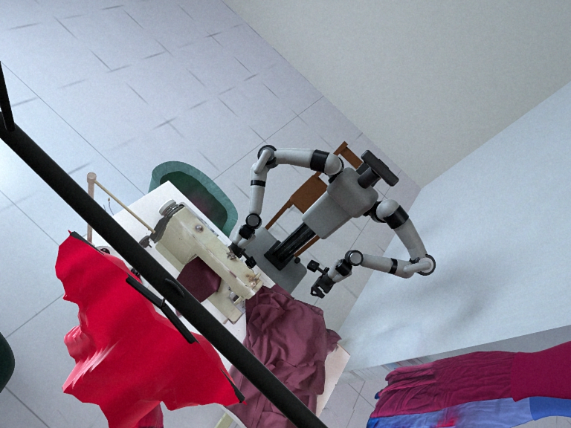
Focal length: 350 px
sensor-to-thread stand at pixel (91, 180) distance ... 3 feet
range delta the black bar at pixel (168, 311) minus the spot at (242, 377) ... -3 feet
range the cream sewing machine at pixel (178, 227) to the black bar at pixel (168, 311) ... 3 feet
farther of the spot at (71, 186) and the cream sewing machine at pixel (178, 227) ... The cream sewing machine at pixel (178, 227)
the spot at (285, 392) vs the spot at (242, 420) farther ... The spot at (242, 420)
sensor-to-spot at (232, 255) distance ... 5 feet
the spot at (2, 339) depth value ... 5 feet
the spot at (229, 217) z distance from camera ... 7 feet
